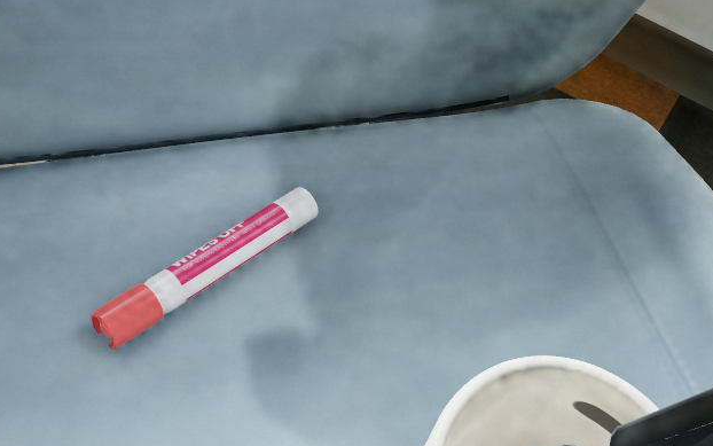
From this vantage point, how far off is the spot at column 498, row 342? No need to be exact. Answer in a sentence.
Answer:
The camera is 43 centimeters from the spot at column 498, row 342.
please estimate depth for the spot at column 287, row 390
No need to be exact. Tell me briefly.
Answer:
About 40 centimeters.
What's the z-distance of the spot at column 89, row 382 from the camera? No need to be exact. Tell me briefly.
Answer:
Approximately 39 centimeters.
Find the distance between the marker at column 206, row 270 and the camera. No need to be exact. Answer in a sentence.
Answer:
Its depth is about 41 centimeters.
Given 80 centimeters, is the spot at column 414, row 250 nearer the camera than that? Write 1 for yes and 0 for no.
Answer:
1
So how far away from us is the spot at column 17, row 60 in this picture? No need to be exact. Tell me briefly.
Answer:
Approximately 42 centimeters.
What depth does the camera see the spot at column 24, row 270 at? No need to be exact. Answer in a sentence.
Answer:
The depth is 41 centimeters.
